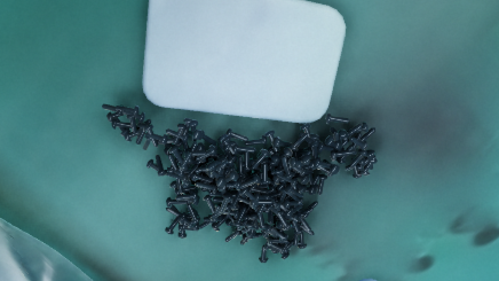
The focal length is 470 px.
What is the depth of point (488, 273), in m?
0.203
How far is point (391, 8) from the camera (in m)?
0.163
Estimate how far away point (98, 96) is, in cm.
17.4
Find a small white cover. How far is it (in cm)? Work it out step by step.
Location: (190, 16)
Edges: (146, 33), (335, 75)
Size in pixels = √((335 − 146)² + (75 − 33)²) = 194 px
Physical size ≈ 6.8 cm
Depth = focal length × physical size ÷ size in pixels = 470 × 6.8 ÷ 194 = 16.5 cm
